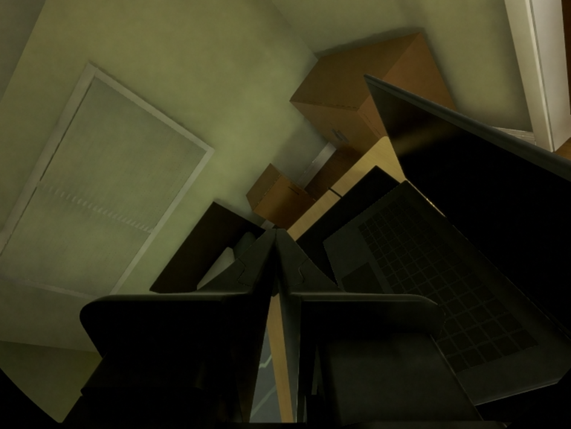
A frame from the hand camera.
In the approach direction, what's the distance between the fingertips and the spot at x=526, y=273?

80 millimeters

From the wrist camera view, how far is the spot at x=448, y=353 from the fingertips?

324 millimeters

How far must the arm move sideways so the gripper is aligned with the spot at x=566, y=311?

Right 261 millimeters

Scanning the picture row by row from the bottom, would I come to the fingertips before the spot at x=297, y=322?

No

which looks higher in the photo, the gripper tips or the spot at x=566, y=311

The gripper tips

